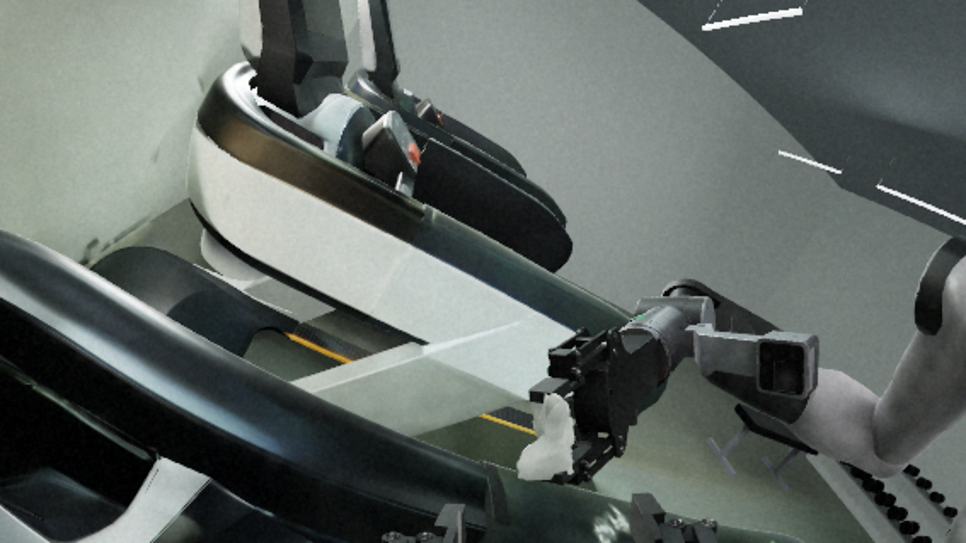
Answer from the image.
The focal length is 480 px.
Could you work out how far sideways the hand needs to shift to line up with the point at x=341, y=414, in cm? Roughly is fine. Don't use digits. -> Thirteen centimetres to the left.
Ignoring left-right and up-down, how far ahead of the fingers along the approach axis is the point at x=539, y=457, in cm? Roughly is fine. Don't use digits. -> Eight centimetres.
Teleop here — fingers closer to the crumpled white wipe located at x=547, y=424 or the point at x=157, y=392? -> The crumpled white wipe located at x=547, y=424.
